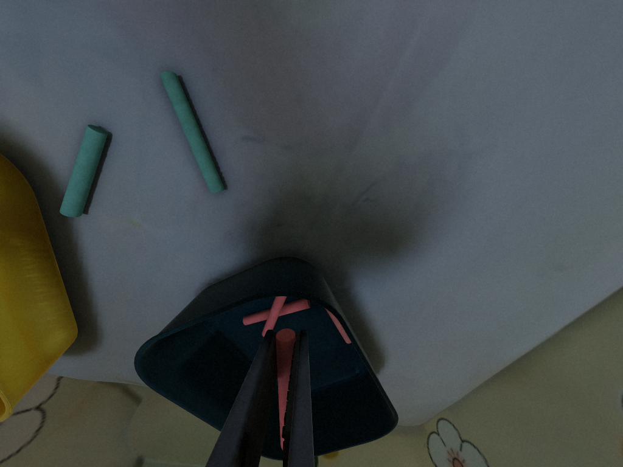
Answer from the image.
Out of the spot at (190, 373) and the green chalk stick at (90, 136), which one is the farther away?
the spot at (190, 373)
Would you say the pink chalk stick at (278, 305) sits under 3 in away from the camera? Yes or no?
no
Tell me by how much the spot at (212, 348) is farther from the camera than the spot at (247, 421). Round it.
5 in
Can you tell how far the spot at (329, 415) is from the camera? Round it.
9 in
